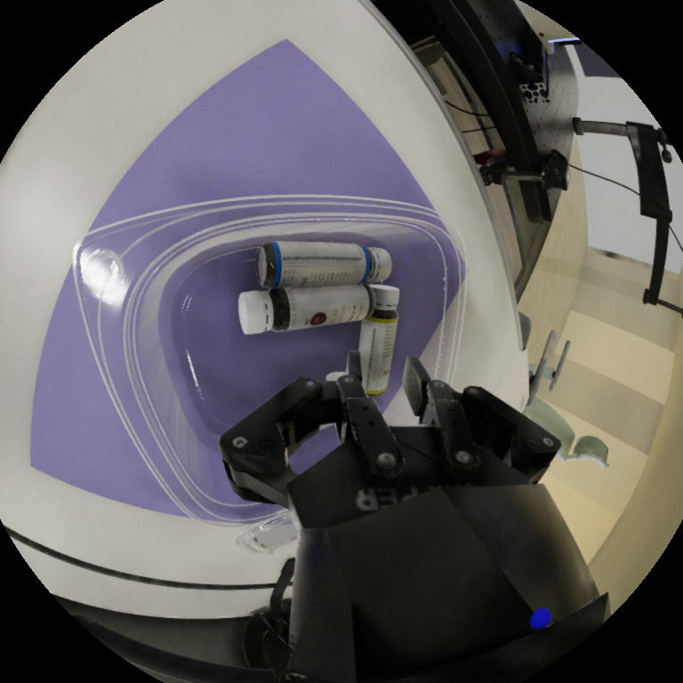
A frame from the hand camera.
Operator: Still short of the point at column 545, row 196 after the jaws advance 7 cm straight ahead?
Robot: yep
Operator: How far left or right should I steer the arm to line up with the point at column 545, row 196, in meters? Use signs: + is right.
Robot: 0.240
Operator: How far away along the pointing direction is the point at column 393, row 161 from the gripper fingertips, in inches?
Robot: 1.5
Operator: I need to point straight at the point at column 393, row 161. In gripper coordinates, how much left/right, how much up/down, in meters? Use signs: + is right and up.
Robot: (0.011, 0.142)
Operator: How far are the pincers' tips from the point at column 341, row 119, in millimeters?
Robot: 166
